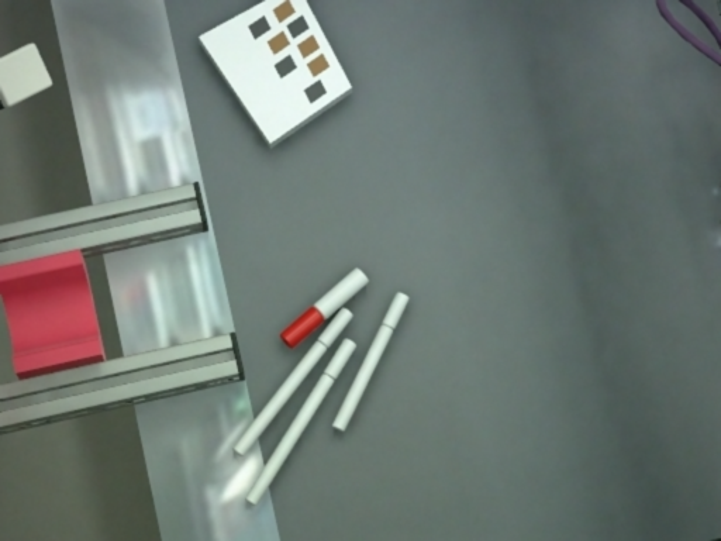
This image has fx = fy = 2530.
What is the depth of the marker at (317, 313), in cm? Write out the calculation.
Actual size ≈ 7.5 cm
Edge pixels: (284, 342), (364, 273)
Size in the image = √((364 - 284)² + (342 - 273)²) = 106 px
Distance = focal length · actual size / size in the image = 2530 · 7.5 / 106 = 179.0 cm
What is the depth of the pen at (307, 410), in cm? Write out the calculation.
Actual size ≈ 13.3 cm
Edge pixels: (250, 502), (351, 341)
Size in the image = √((351 - 250)² + (502 - 341)²) = 190 px
Distance = focal length · actual size / size in the image = 2530 · 13.3 / 190 = 177.1 cm
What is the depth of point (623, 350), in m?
1.780
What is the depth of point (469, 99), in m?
1.819
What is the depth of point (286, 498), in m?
1.753
